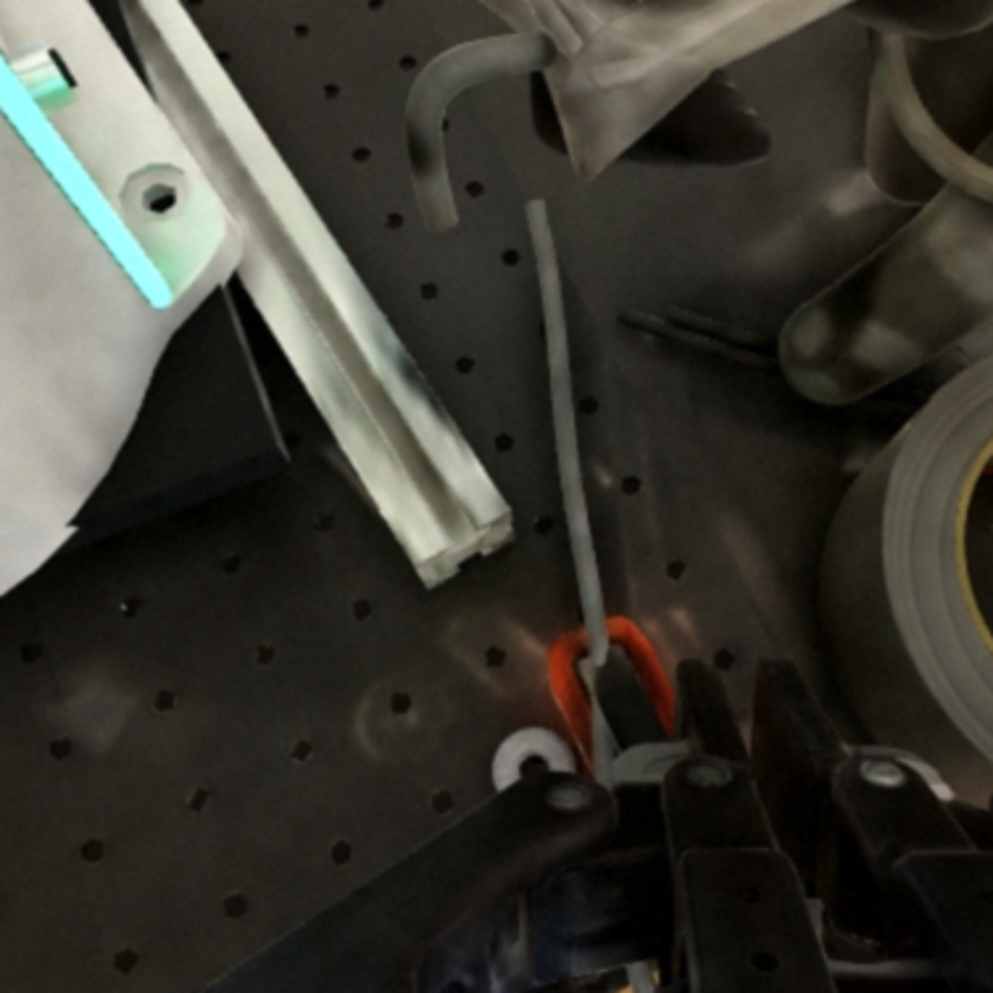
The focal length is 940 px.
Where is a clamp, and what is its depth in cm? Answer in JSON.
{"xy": [633, 686], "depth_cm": 21.2}
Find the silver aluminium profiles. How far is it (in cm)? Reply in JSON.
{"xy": [422, 483], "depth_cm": 22.7}
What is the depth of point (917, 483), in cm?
20.6
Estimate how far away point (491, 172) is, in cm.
27.7
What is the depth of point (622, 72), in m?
0.124
